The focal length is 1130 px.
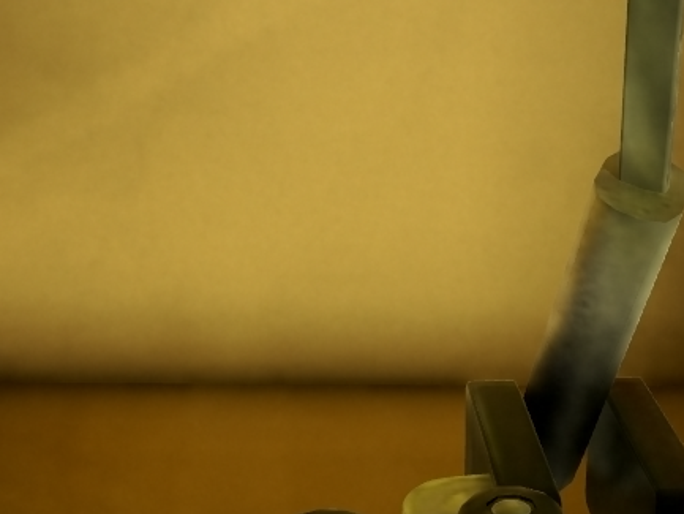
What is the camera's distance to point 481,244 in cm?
41.8

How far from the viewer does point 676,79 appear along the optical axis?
0.122 metres

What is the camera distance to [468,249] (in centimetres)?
42.0

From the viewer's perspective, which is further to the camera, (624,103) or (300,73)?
(300,73)

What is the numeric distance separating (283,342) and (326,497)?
0.066 meters

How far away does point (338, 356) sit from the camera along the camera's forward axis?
17.86 inches

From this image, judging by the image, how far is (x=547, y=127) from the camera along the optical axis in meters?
0.387

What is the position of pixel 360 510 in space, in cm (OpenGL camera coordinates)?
(0.7, -9.4, -41.2)

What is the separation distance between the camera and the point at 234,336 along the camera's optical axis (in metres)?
0.446

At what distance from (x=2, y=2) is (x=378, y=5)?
11.6 centimetres

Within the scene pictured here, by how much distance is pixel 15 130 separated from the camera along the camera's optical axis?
388 mm

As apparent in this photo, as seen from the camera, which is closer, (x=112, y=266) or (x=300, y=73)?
(x=300, y=73)

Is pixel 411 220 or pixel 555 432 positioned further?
pixel 411 220

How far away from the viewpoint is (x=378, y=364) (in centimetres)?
45.6

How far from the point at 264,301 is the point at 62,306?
0.254ft

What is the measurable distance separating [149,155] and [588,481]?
0.258 m

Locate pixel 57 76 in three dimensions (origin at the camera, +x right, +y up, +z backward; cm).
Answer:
(-9.2, 5.8, -37.6)

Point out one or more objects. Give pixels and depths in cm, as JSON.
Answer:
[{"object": "thin metal utensil", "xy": [621, 255], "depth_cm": 13.4}]
